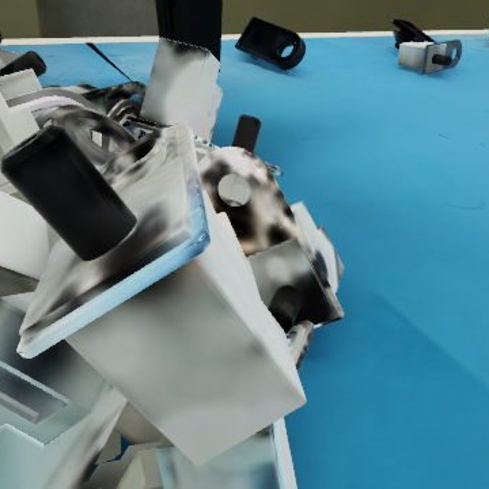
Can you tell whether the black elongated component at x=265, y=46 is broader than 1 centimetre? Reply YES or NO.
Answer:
YES
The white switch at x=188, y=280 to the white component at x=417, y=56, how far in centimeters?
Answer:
roughly 31.9 centimetres
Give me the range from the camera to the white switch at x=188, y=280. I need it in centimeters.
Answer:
roughly 4.4 centimetres
